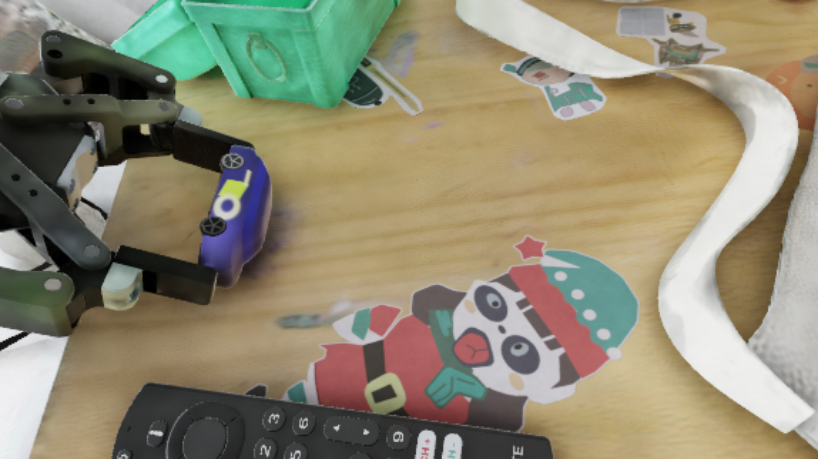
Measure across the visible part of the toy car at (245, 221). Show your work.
Real size ≈ 2.7 cm
Edge pixels: (209, 209), (266, 228)
Size in the image = sqrt((266 - 209)^2 + (228 - 209)^2) = 60 px
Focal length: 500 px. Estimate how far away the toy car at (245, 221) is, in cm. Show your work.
Distance from the camera = focal length * real size / size in the image = 500 * 2.7 / 60 = 22.5 cm
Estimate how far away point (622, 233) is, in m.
0.219
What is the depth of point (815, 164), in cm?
20.8
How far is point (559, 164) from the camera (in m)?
0.246
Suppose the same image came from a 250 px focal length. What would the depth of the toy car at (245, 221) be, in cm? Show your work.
Distance from the camera = focal length * real size / size in the image = 250 * 2.7 / 60 = 11.2 cm
